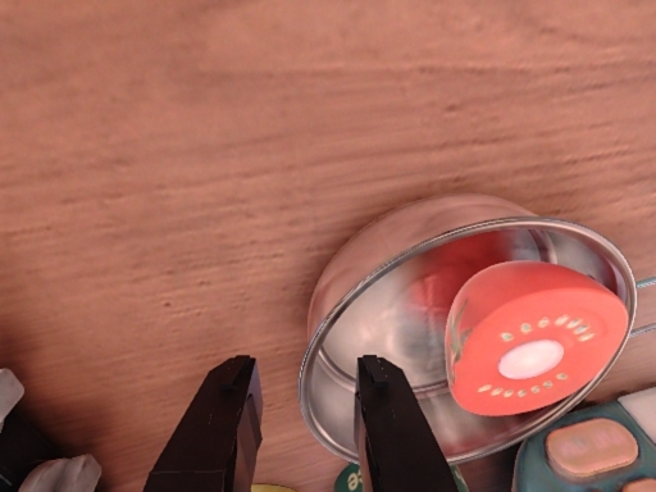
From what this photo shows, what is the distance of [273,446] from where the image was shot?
16.2 centimetres

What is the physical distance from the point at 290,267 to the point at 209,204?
31 mm

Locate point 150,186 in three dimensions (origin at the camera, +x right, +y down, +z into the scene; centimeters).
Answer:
(-4.6, -1.5, 9.5)

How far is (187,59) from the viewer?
0.08 m

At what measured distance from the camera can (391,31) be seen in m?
0.09

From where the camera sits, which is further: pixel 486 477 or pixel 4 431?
pixel 486 477

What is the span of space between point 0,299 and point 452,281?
0.452ft

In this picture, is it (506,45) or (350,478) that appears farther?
(350,478)

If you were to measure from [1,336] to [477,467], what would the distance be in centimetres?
22.2

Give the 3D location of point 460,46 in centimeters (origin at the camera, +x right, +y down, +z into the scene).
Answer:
(3.2, -4.9, 8.9)

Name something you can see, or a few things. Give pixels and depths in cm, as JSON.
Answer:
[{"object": "tomato", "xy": [495, 368], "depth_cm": 10.6}]

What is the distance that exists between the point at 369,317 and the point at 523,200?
0.204 ft

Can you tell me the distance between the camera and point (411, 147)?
10.0 centimetres

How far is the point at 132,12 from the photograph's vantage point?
0.249ft

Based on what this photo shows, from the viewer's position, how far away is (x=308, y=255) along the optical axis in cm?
11.3

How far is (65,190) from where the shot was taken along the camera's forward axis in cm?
9.2

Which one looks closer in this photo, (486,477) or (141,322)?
(141,322)

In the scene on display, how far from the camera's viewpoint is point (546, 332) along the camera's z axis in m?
0.10
